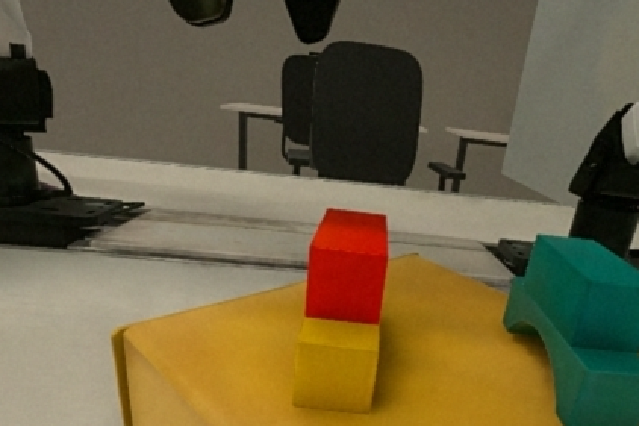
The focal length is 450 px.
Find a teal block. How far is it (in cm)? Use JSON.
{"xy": [623, 320], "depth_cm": 14.8}
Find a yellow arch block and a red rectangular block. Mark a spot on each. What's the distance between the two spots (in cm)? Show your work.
Yellow arch block: pixel (332, 344), depth ~ 13.5 cm
Red rectangular block: pixel (358, 290), depth ~ 14.4 cm
Offset in the image plane ~ 1.8 cm
Depth offset = 14.4 - 13.5 = 0.9 cm
Straight-line distance = sqrt(offset in the image plane**2 + depth offset**2) = sqrt(1.8**2 + 0.9**2) = 2.0 cm
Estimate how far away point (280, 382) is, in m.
0.155
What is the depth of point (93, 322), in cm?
30.0
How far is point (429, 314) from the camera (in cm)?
21.7
